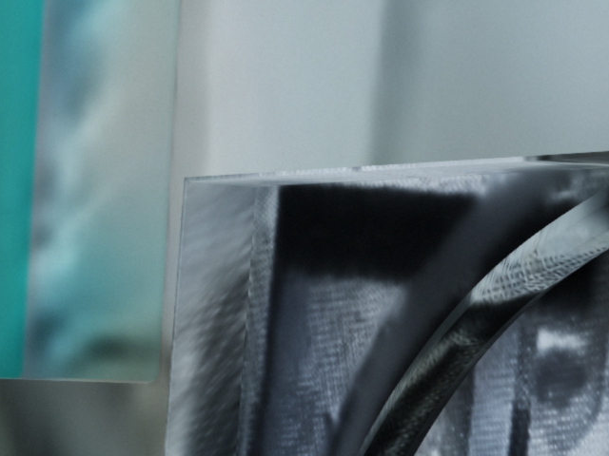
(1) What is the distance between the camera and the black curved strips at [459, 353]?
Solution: approx. 1.1 meters
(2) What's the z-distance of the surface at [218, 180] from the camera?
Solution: approx. 1.3 meters
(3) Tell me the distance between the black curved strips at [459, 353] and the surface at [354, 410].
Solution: approx. 0.1 meters
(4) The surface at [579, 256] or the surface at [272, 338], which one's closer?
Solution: the surface at [579, 256]
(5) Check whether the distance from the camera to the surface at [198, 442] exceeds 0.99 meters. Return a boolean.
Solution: true
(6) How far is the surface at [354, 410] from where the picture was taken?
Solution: approx. 1.2 meters
